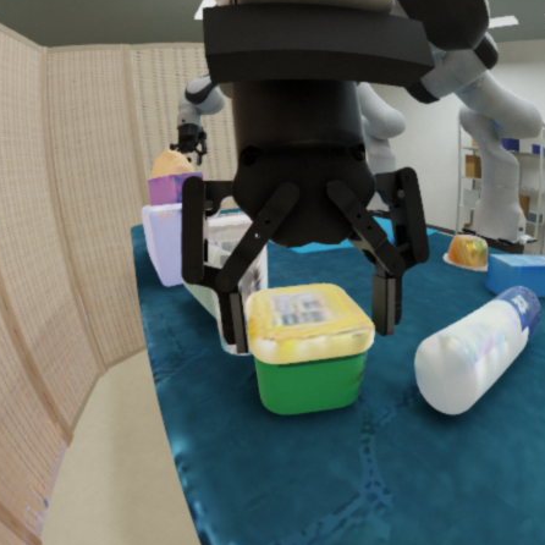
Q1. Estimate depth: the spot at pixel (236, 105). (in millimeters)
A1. Roughly 152 mm from the viewpoint.

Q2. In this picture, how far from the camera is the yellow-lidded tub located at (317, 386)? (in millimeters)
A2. Depth: 168 mm.

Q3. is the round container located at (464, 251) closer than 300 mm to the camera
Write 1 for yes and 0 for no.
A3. 0

